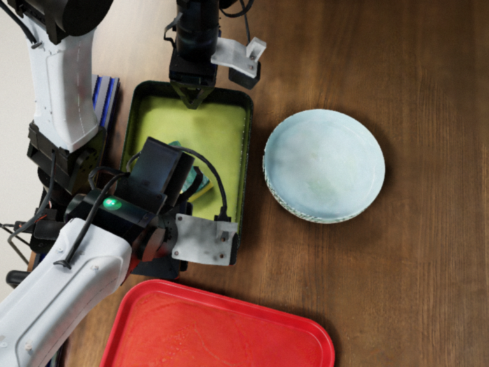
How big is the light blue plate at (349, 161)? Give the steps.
True size ≈ 18.3 cm
Opposite edges: (264, 164), (384, 164)
Size in pixels = 384 - 264 = 120 px
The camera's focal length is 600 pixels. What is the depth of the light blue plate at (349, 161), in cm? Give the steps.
Distance from the camera = focal length * true size / size in pixels = 600 * 18.3 / 120 = 91.5 cm
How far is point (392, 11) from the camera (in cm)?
107.5
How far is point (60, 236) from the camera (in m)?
0.519
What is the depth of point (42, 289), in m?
0.464
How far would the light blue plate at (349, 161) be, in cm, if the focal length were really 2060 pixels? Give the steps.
Distance from the camera = focal length * true size / size in pixels = 2060 * 18.3 / 120 = 314.1 cm
